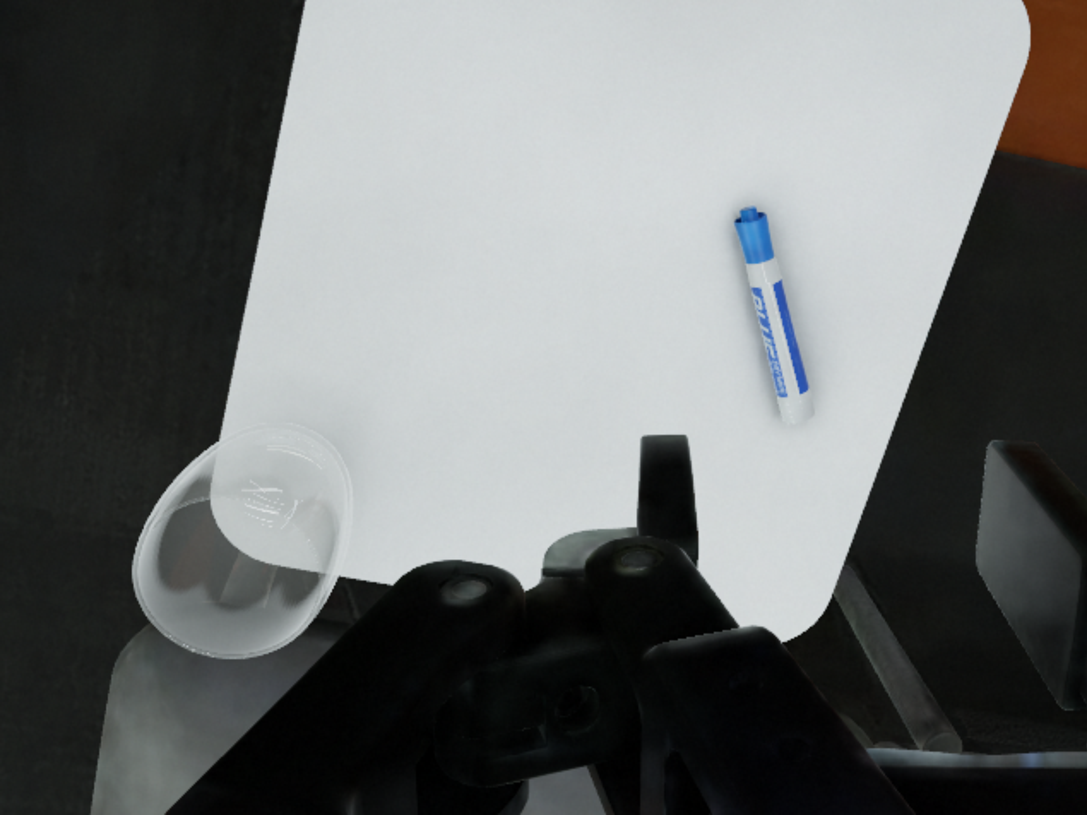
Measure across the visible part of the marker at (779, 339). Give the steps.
Real size ~ 9.2 cm
Edge pixels: (761, 263), (800, 422)
Apparent size = sqrt((800 - 761)**2 + (422 - 263)**2) = 164 px
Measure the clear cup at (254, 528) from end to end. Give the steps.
Real size ~ 11.4 cm
Edge pixels: (184, 646), (313, 431)
Apparent size = sqrt((313 - 184)**2 + (646 - 431)**2) = 251 px
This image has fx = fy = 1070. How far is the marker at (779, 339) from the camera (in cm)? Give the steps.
Distance = focal length * real size / apparent size = 1070 * 9.2 / 164 = 60.0 cm
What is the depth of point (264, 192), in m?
1.152
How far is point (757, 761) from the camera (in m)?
0.081
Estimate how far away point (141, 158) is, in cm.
112.9
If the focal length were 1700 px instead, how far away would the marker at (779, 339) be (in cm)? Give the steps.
Distance = focal length * real size / apparent size = 1700 * 9.2 / 164 = 95.4 cm
